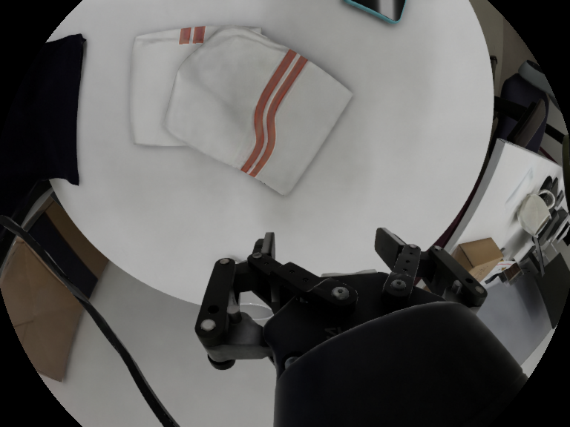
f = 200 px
> What's the length of the vector from the white dish towel seen at (246, 78) to point (130, 144)? Tell me briefly.
Roughly 19.5 centimeters.
> What's the length of the vector from point (414, 318) to point (228, 371)? Tell me briefly.
Roughly 83.6 centimeters.
> What's the length of the vector from point (378, 121) to point (381, 21)? Tell me briefly.
Roughly 12.9 centimeters.
> What's the length of the vector from point (138, 70) to point (131, 250)? Tell me briefly.
Roughly 37.8 centimeters.
